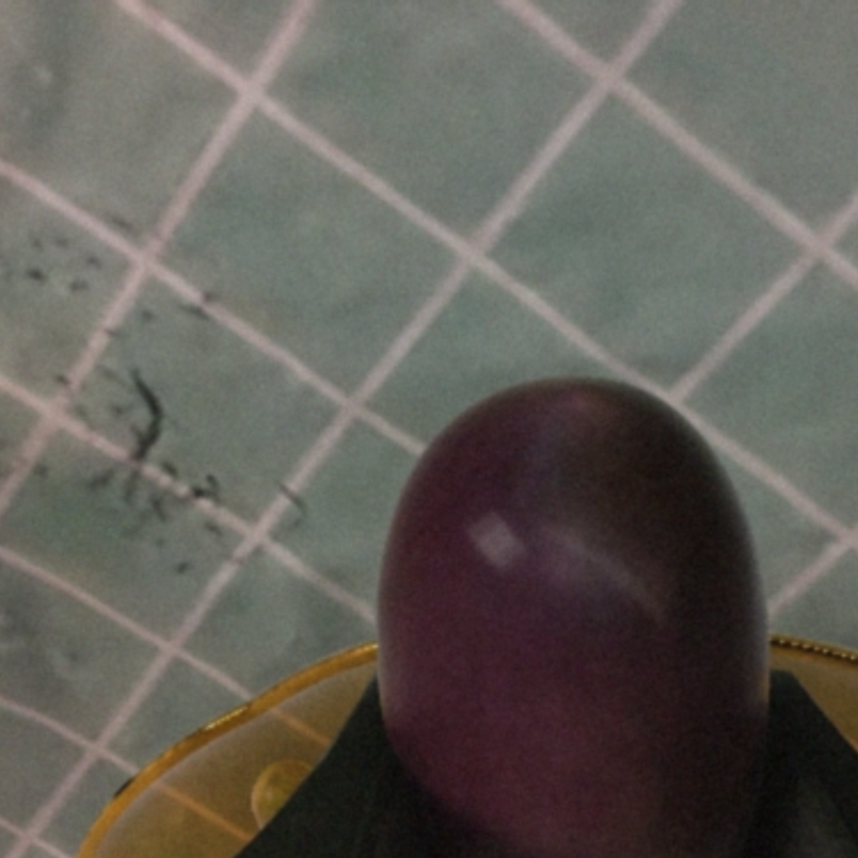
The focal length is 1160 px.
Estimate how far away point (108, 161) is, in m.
0.21
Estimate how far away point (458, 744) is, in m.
0.12
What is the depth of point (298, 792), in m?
0.12
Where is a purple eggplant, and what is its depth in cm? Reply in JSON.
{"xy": [561, 511], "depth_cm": 10.5}
